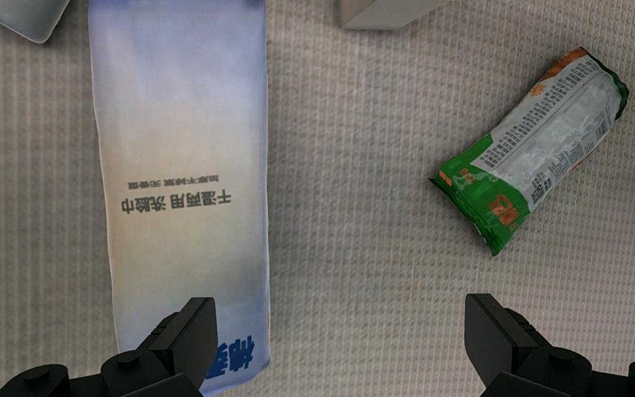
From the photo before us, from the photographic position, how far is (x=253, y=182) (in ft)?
0.73

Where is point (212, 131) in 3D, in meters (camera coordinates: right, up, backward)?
(-0.053, 0.034, -0.212)

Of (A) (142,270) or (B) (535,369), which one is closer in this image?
(B) (535,369)

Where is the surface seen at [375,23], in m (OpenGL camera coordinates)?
(0.044, 0.133, -0.318)

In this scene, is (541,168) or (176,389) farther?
(541,168)

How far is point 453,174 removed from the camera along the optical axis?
348 mm

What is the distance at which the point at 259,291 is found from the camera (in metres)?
0.24

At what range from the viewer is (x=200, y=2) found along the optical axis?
203 mm

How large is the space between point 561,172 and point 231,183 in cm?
29.4

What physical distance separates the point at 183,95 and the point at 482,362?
0.17 m

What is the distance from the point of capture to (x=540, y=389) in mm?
77

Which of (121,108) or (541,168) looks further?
(541,168)

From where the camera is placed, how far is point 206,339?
13.4 cm

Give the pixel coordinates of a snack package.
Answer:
(516, 185)

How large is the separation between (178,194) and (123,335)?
80 mm

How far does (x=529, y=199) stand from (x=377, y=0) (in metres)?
0.21

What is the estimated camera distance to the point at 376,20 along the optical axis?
0.31 meters

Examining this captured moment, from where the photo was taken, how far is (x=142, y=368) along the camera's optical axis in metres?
0.10
